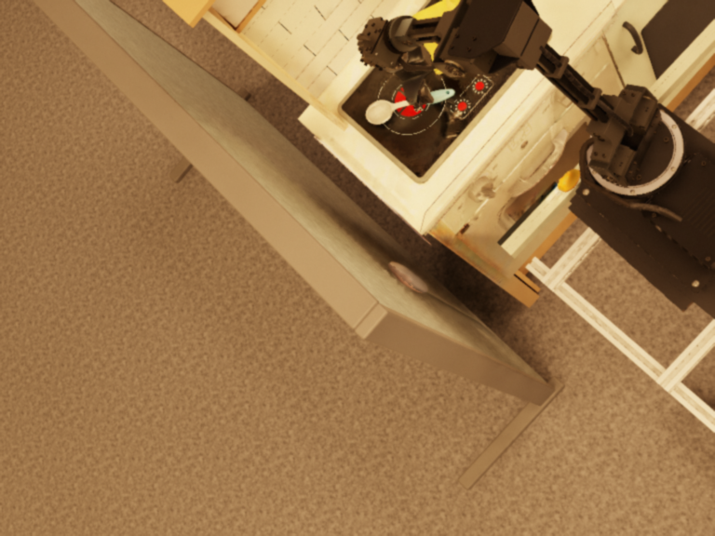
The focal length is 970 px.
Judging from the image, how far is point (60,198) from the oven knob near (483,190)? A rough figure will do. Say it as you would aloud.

One hundred forty-five centimetres

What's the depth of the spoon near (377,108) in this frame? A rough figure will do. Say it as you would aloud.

One hundred forty-two centimetres

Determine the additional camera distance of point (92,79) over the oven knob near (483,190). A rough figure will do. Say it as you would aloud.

One hundred fourteen centimetres

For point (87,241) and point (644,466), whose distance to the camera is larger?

Point (87,241)

